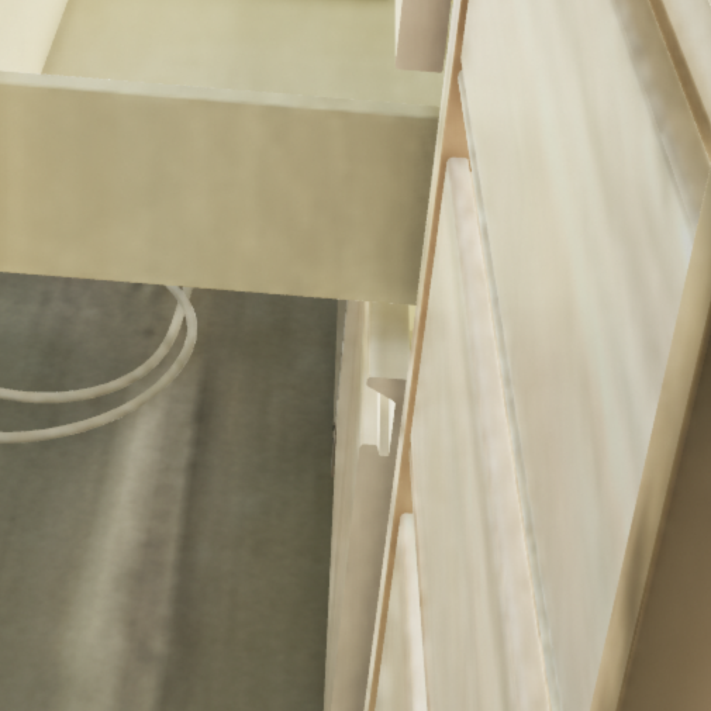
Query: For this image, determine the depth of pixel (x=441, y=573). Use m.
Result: 0.66 m
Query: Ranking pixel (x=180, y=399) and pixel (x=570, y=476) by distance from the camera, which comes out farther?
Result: pixel (x=180, y=399)
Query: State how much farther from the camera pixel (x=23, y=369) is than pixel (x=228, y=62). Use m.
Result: 0.43 m
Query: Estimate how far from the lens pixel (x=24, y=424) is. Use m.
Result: 1.39 m
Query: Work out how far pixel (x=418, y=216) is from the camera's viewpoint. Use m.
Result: 0.82 m
